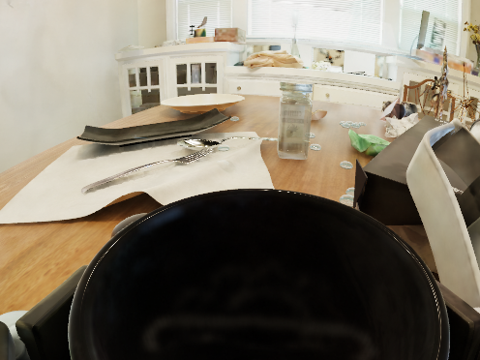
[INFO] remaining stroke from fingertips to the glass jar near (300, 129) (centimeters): 30
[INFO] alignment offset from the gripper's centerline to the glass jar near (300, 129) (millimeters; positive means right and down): (76, -78)
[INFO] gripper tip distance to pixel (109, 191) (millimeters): 269
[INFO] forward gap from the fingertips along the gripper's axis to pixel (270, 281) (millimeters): 14
